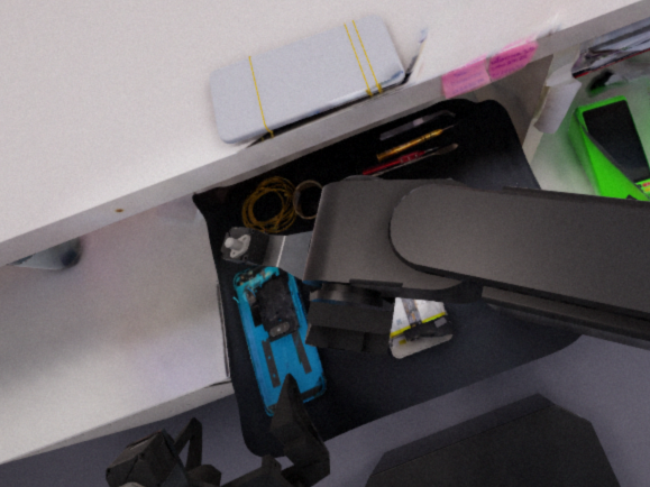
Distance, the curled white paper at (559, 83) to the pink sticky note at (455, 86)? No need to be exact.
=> 0.16m.
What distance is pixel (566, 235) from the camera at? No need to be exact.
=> 0.14m.
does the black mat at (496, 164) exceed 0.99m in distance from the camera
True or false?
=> False.
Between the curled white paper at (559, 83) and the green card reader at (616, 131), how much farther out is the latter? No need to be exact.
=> 0.12m.
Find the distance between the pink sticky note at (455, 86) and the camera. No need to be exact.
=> 0.29m.
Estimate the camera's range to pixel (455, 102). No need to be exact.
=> 0.47m.
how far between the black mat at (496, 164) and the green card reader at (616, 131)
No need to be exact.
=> 0.23m.
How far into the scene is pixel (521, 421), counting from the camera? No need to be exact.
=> 0.92m.
